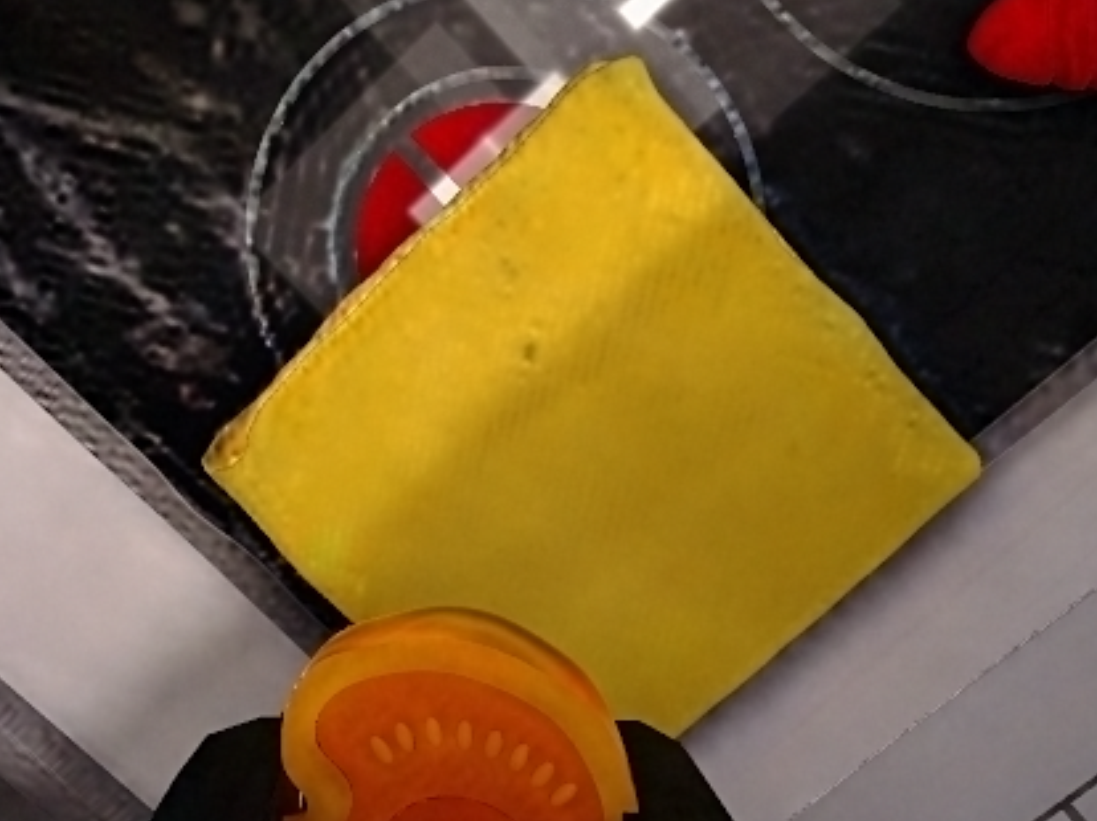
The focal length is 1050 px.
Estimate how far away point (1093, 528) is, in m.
0.200
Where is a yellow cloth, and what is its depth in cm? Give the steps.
Pixel: (571, 356)
Edge pixels: (402, 242), (770, 657)
Size in pixels = √((770 − 402)² + (657 − 242)²) = 555 px
Actual size ≈ 10.2 cm
Depth = focal length × actual size ÷ size in pixels = 1050 × 10.2 ÷ 555 = 19.3 cm
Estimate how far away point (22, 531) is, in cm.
20.2
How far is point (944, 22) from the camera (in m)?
0.175
